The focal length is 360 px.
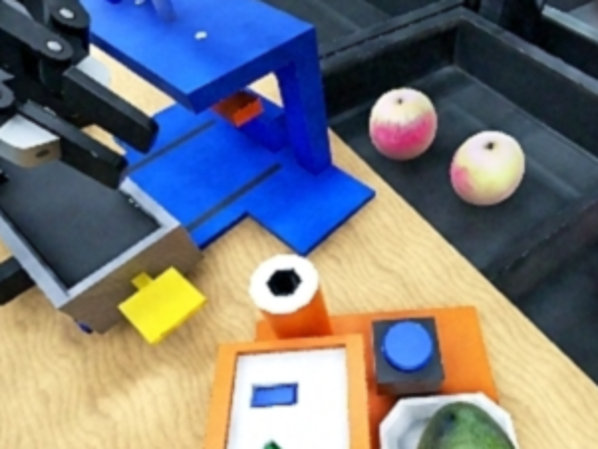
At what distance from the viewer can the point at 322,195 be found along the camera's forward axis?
0.329m

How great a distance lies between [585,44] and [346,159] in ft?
1.429

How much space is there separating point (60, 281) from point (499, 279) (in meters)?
0.334

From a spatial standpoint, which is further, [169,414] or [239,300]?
[239,300]

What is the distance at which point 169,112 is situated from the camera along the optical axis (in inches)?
17.33

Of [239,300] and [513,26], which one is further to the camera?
[513,26]

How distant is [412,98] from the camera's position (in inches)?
17.07

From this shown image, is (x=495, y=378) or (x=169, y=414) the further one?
(x=169, y=414)

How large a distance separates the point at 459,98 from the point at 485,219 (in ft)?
0.792

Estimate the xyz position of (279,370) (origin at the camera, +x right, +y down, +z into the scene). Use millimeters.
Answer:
(-9, 77, 185)

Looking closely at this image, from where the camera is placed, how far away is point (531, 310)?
0.316 meters

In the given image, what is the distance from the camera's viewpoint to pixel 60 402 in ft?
0.850

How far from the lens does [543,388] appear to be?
7.70 inches

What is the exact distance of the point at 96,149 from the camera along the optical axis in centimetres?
18.0

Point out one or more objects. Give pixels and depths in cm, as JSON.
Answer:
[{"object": "divider", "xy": [593, 205], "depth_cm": 33.0}, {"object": "blue stand", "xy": [273, 183], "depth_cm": 34.8}]

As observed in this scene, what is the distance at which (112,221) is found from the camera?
30.1 cm

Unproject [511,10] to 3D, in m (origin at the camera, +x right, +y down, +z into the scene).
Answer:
(0.317, -0.308, 0.528)

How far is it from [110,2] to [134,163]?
12.7cm
